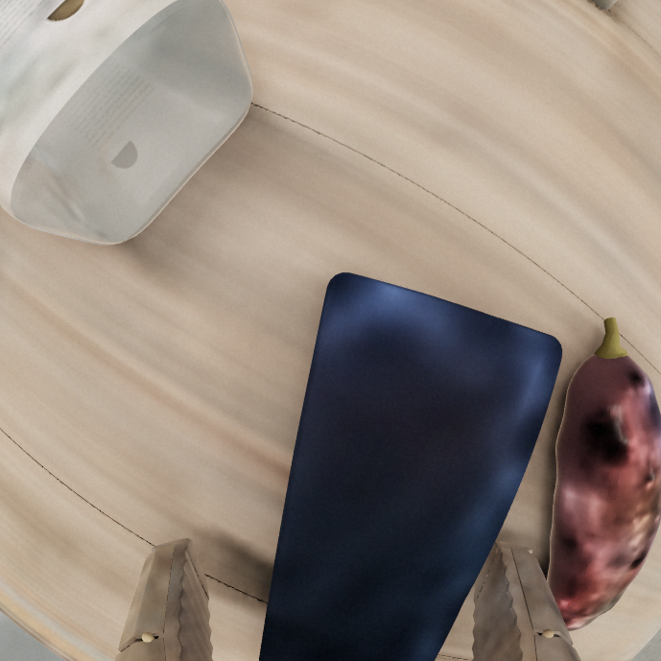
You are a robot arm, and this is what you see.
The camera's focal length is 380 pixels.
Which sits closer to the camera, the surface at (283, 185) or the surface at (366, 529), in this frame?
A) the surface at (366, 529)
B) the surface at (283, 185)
A
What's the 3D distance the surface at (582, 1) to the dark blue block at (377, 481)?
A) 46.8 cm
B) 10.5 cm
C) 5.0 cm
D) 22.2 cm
D
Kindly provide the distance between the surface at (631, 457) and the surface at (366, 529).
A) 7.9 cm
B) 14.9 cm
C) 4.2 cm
A
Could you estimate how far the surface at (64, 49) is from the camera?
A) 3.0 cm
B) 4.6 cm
B
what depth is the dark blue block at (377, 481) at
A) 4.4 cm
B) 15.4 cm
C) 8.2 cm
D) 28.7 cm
C
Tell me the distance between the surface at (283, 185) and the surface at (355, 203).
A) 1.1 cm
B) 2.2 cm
B
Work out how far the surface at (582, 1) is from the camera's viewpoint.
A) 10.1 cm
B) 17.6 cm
A
